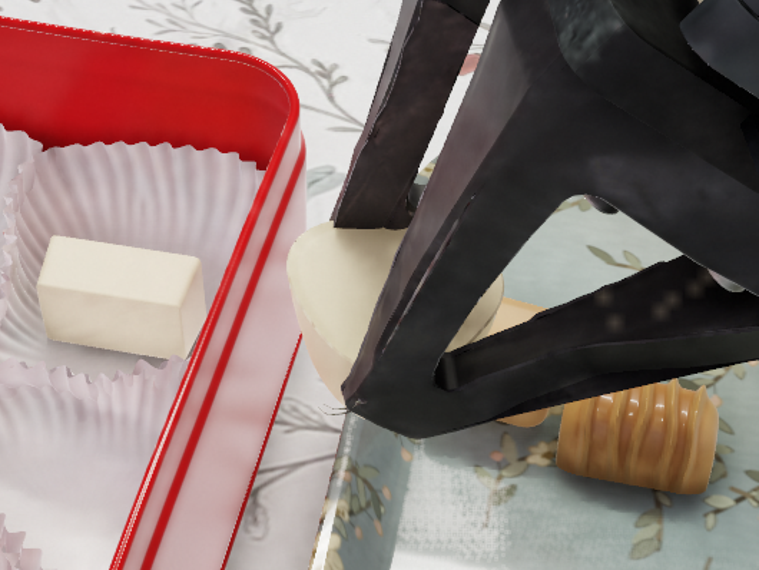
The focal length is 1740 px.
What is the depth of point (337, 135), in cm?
44.9
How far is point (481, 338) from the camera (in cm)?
26.7
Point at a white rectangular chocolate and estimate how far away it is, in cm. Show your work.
Pixel: (95, 290)
Edges: (37, 285), (205, 311)
Span in pixels = √((205 - 37)² + (311 - 285)²) = 170 px
Physical span ≈ 3.8 cm
Distance from the camera = focal length × physical span / span in pixels = 1740 × 3.8 / 170 = 38.9 cm
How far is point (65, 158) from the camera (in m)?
0.405
